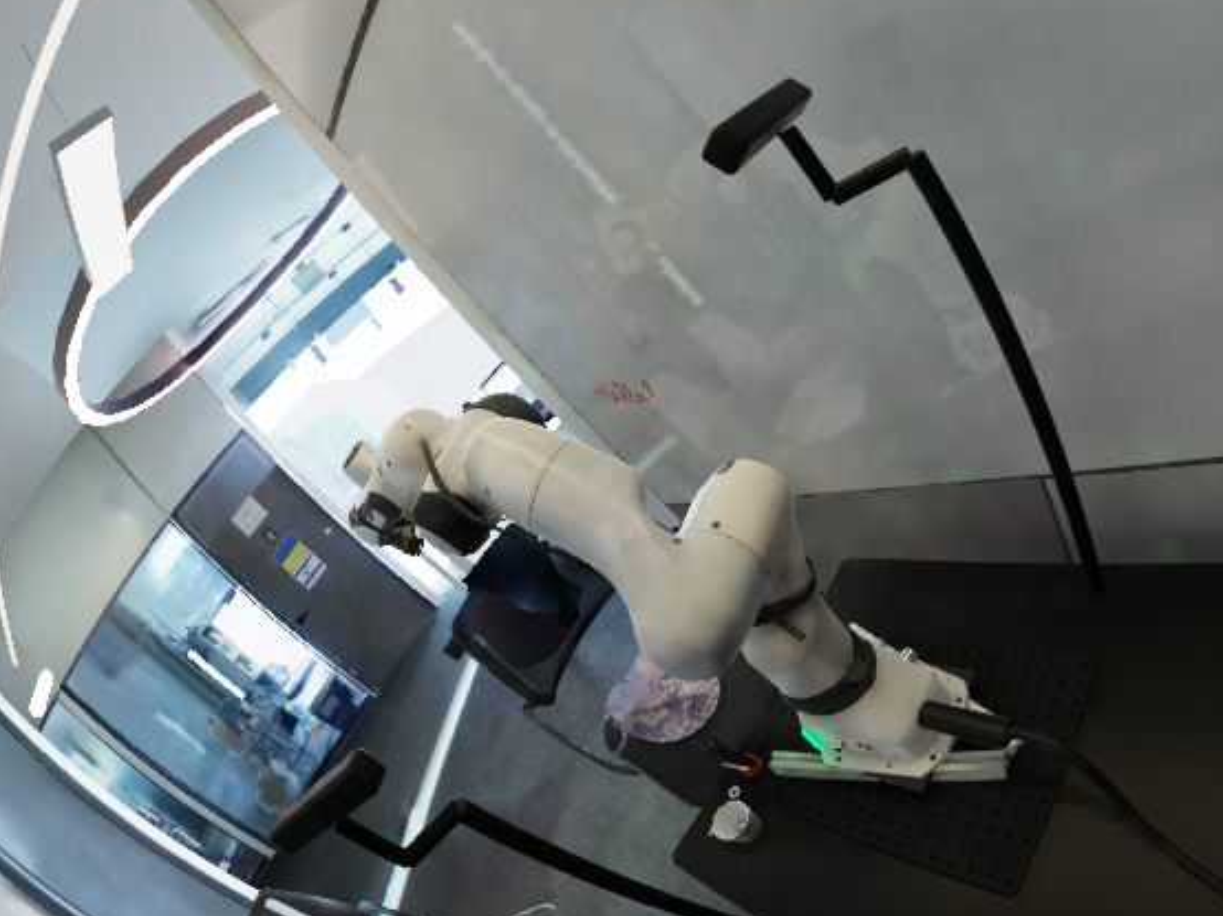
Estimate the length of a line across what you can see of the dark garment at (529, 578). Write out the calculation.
Actual size: about 24.4 cm
Edge pixels: (479, 559), (580, 598)
Size in pixels = sqrt((580 - 479)^2 + (598 - 559)^2) = 108 px
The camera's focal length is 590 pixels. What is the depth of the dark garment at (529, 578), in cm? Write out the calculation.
Distance from the camera = focal length * actual size / size in pixels = 590 * 24.4 / 108 = 133.3 cm
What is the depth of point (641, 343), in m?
1.05
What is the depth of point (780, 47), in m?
0.52
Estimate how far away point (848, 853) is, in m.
0.62
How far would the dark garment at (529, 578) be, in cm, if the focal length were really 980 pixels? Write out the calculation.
Distance from the camera = focal length * actual size / size in pixels = 980 * 24.4 / 108 = 221.4 cm
